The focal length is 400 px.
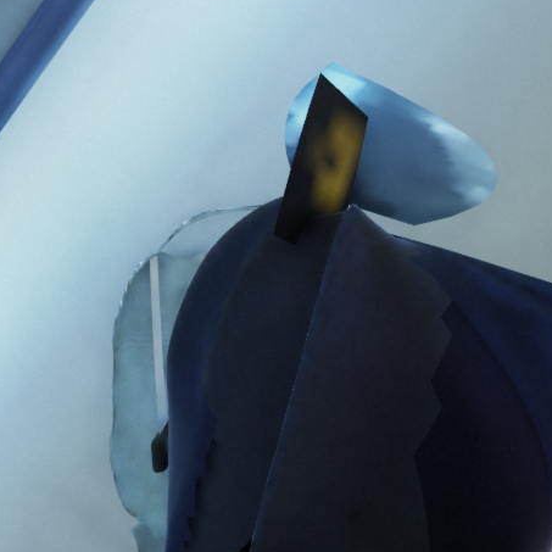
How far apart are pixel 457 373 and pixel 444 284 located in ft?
0.084

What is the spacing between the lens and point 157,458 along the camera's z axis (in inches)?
7.63

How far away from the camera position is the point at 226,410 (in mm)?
128

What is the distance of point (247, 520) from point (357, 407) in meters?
0.071

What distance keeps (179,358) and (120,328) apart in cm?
9.6

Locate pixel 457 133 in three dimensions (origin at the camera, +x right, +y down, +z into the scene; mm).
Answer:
(62, -47, 134)

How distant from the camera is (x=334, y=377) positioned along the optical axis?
77 mm

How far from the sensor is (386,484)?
0.242 feet

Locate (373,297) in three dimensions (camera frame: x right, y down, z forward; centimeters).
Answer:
(2.1, 0.5, 8.3)

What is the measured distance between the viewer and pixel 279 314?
11.6 centimetres

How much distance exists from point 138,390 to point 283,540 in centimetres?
22.7

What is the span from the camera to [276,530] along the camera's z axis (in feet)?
0.238

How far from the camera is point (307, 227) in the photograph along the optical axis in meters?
0.116

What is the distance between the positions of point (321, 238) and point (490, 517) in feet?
0.243

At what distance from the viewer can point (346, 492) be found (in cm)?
7.3

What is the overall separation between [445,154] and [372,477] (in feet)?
0.348

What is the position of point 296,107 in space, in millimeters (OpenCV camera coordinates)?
(8, -55, 136)

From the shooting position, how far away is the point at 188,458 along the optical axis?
14.4 cm
